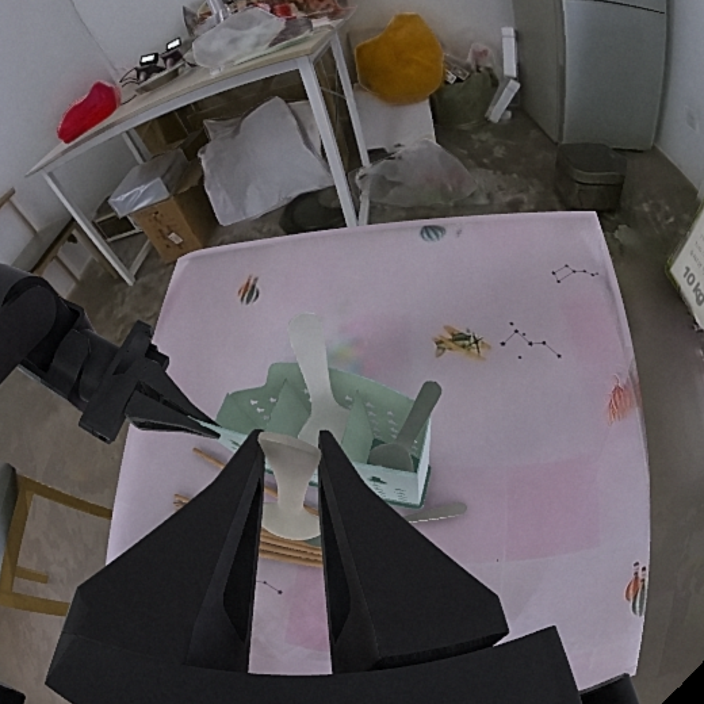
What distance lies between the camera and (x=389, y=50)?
1.24 m

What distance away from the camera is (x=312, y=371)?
10.15 inches

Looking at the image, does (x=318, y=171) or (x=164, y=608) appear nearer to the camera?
(x=164, y=608)

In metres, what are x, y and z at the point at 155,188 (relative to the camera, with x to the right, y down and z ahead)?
(-0.761, -0.629, 1.159)

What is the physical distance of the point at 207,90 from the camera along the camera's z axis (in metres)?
0.73

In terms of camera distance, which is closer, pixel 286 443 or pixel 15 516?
pixel 286 443

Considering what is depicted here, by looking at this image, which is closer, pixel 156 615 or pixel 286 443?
pixel 156 615

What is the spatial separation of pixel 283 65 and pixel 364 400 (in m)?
0.85

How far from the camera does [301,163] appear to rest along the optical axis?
1.37 m

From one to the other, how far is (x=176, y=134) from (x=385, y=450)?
1.74 m

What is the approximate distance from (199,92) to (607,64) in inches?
65.08

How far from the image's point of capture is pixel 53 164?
2.928ft

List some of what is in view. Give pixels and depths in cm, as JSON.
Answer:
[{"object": "desk", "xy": [253, 67], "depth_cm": 62.5}, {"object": "yellow plastic bag", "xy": [412, 49], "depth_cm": 122.3}, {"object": "clear plastic bag", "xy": [428, 186], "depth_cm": 126.6}, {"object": "white plastic bag", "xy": [253, 34], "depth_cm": 63.6}, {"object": "off-white spoon", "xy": [294, 456], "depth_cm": 9.5}]

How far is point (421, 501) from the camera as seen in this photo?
0.33 meters

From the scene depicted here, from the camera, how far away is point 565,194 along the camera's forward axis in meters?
1.16

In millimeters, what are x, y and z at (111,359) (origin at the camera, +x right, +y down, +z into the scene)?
(-187, 10, 240)

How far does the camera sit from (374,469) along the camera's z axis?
224 mm

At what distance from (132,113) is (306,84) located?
503 millimetres
